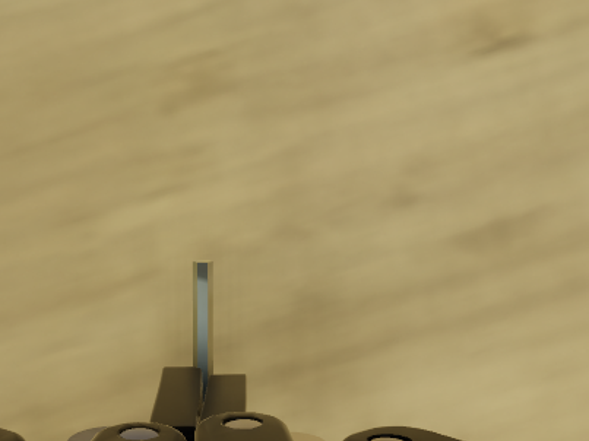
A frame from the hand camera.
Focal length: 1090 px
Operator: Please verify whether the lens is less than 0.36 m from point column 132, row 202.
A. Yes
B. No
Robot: A
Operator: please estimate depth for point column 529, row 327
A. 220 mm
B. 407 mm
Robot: A
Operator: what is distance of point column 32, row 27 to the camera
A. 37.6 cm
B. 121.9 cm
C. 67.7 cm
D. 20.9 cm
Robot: D
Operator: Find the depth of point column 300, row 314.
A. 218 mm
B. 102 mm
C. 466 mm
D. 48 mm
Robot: A
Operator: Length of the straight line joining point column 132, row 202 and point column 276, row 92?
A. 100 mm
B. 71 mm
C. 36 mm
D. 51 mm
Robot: C
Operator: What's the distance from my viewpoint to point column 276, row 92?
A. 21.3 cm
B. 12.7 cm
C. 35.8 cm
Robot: A
